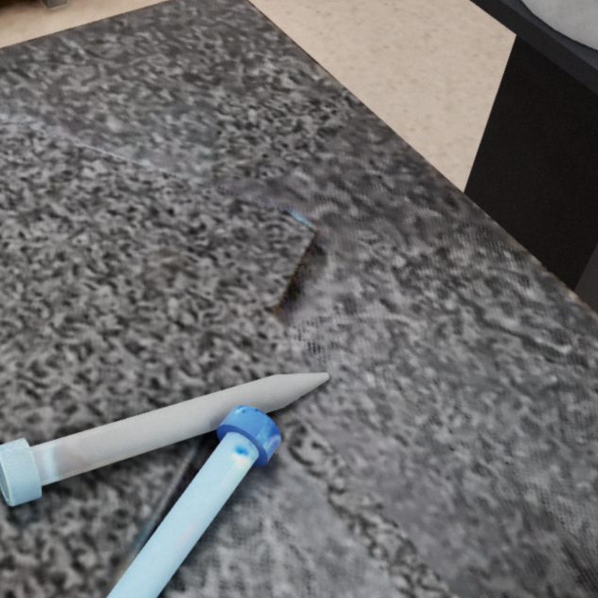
### Pick the nearer of pixel (172,516) and pixel (342,215).
pixel (172,516)

### does pixel (76,547) sit closer to the lens than pixel (3,105) does
yep

### Is the blue capped tubes at (161,552) set back farther from the camera than pixel (9,221)?
nope

### From this vantage point, how far off is pixel (73,300)?
41.7 cm

